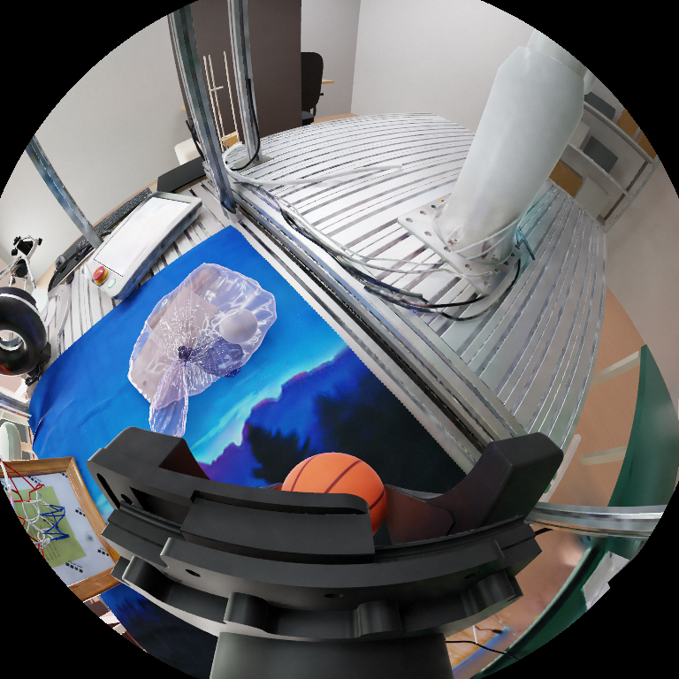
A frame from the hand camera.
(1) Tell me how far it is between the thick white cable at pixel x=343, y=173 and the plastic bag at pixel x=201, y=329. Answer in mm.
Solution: 429 millimeters.
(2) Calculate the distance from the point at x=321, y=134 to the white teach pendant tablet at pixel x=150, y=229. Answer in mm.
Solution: 581 millimeters.
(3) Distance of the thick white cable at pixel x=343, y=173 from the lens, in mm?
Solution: 472 millimeters.
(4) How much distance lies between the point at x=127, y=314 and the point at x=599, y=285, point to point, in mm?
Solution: 1199 millimeters.
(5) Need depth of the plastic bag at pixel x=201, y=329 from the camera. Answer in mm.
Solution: 336 millimeters.
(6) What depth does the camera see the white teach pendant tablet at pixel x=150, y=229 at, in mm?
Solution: 455 millimeters.
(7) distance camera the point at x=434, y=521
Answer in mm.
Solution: 66 millimeters.
